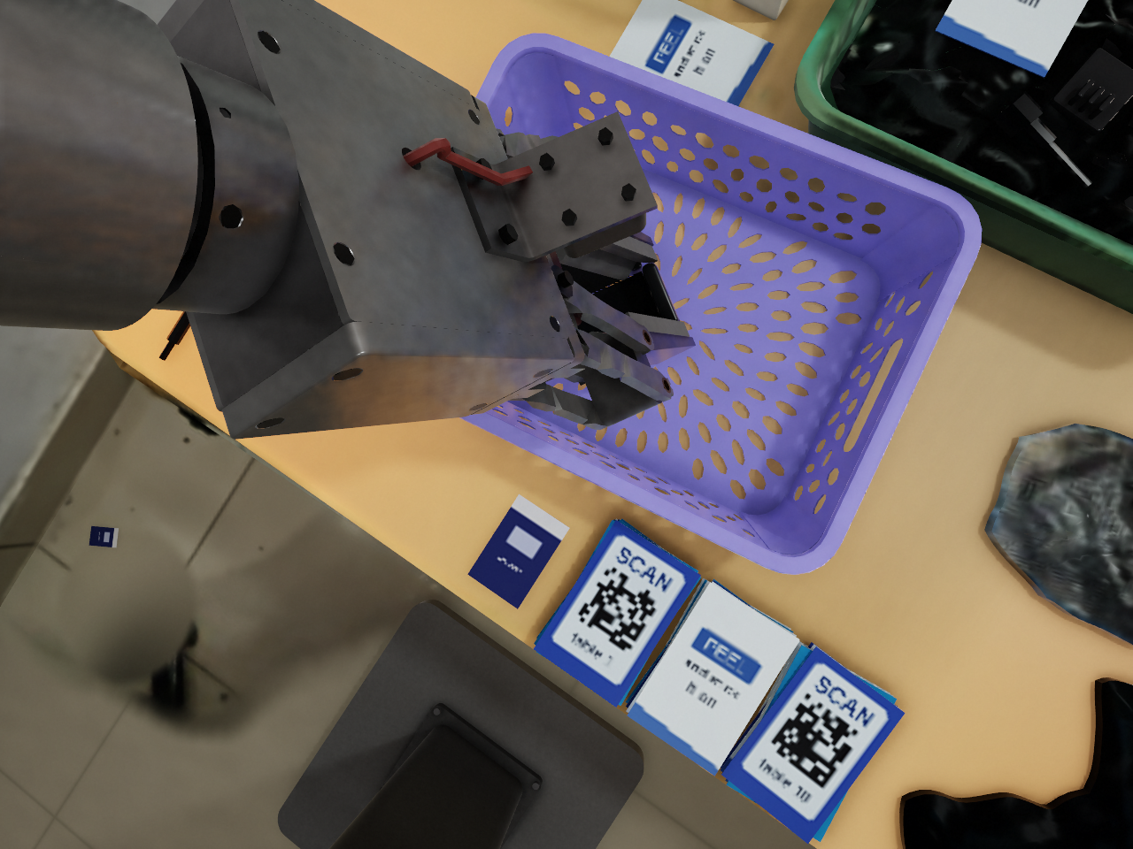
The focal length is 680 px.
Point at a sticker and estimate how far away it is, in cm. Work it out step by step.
Location: (805, 739)
Edge pixels: (764, 809), (860, 680)
Apparent size = √((860 - 764)² + (809 - 680)²) = 161 px
Real size ≈ 7.8 cm
Depth = focal length × real size / apparent size = 680 × 7.8 / 161 = 32.9 cm
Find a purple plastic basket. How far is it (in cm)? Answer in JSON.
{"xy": [934, 217], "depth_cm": 30.3}
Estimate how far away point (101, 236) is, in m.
0.090
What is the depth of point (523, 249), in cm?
17.1
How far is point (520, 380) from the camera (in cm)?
17.5
